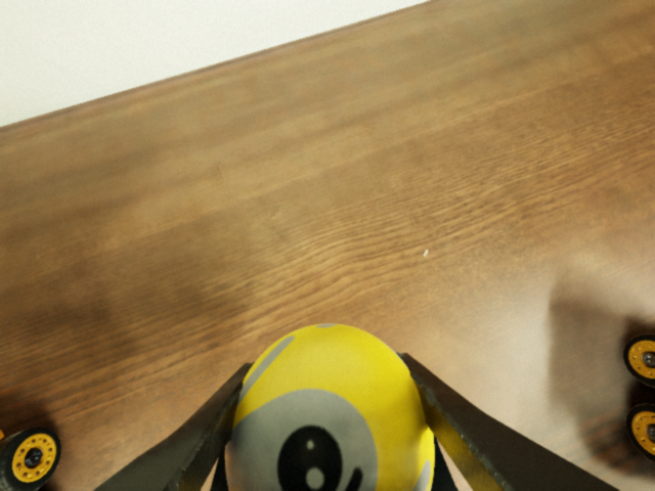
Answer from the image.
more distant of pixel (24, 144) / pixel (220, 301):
Pixel (24, 144).
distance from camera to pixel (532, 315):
18.6 centimeters.
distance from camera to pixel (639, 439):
15.8 centimeters.
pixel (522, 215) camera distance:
20.7 centimeters.
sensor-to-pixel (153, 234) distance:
19.8 centimeters.
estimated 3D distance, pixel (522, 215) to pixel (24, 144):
41.8 centimeters.
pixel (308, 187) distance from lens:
21.1 centimeters.
